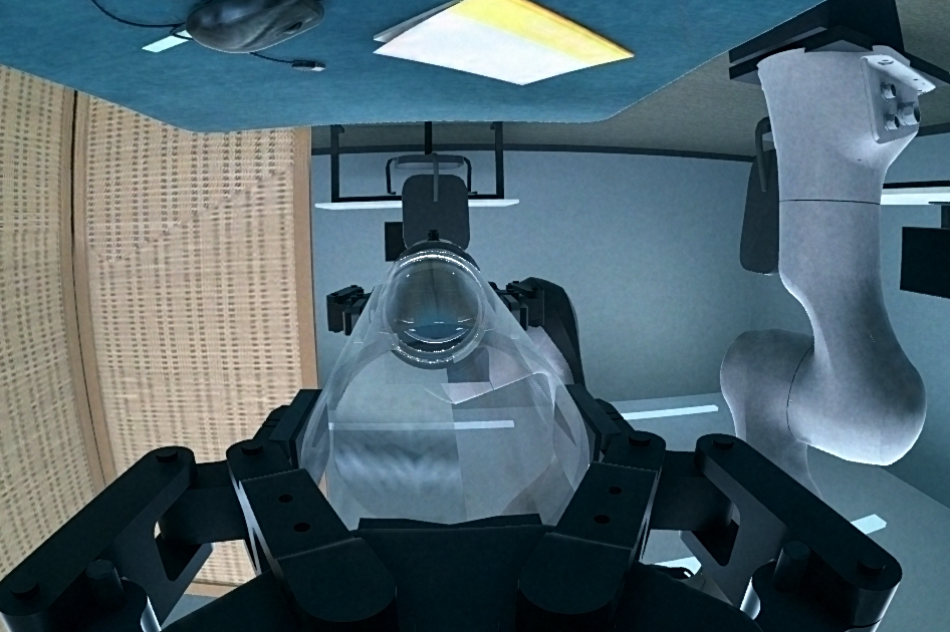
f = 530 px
[request] how much sideways and how much vertical for the gripper to target the black computer mouse at (x=213, y=22)
[reply] left: 15.6 centimetres, then up: 19.4 centimetres
[request] Along the approach direction, how far must the gripper still advance to reach the black computer mouse at (x=213, y=22)?
[reply] ~20.7 centimetres
